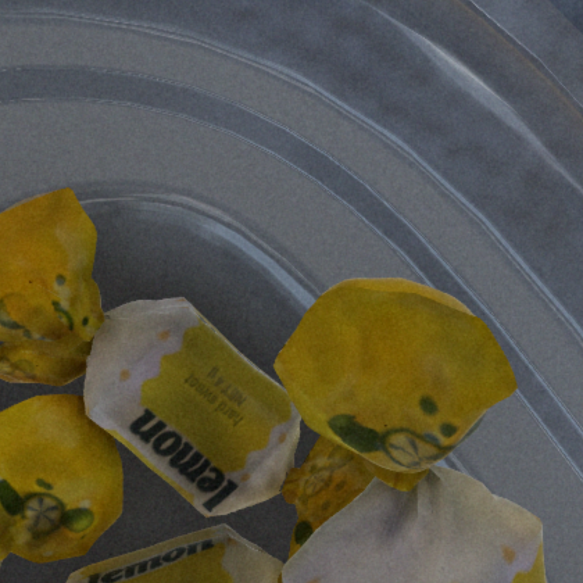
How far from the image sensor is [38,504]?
105 millimetres

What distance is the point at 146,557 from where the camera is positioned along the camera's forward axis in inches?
4.22

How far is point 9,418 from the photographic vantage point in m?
0.103

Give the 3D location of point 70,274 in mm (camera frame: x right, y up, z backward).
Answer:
(-21, 2, -102)

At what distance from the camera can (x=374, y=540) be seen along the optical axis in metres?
0.062

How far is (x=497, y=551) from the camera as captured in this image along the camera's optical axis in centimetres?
6.1

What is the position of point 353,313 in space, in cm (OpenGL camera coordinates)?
(0.3, -0.1, -5.4)

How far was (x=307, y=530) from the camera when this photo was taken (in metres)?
0.106

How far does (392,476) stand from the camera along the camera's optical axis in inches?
2.42

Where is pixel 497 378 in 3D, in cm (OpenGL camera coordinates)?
(1.1, -0.5, -5.3)

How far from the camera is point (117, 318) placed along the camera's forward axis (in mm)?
102

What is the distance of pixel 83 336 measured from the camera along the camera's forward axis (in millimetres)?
102
